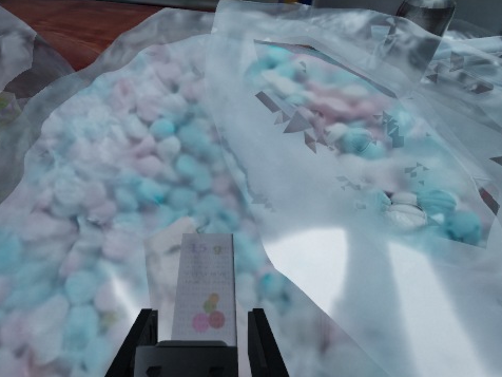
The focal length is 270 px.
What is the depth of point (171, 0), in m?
1.039
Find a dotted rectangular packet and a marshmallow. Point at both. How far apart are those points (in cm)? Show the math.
Dotted rectangular packet: at (215, 278), depth ≈ 21.3 cm
Marshmallow: at (420, 215), depth ≈ 21.2 cm
Difference across the image ≈ 16.7 cm
Depth difference = 21.3 - 21.2 = 0.1 cm
Straight-line distance = √(difference across the image² + depth difference²) = √(16.7² + 0.1²) = 16.7 cm
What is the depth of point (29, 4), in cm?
109.3
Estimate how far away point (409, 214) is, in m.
0.213
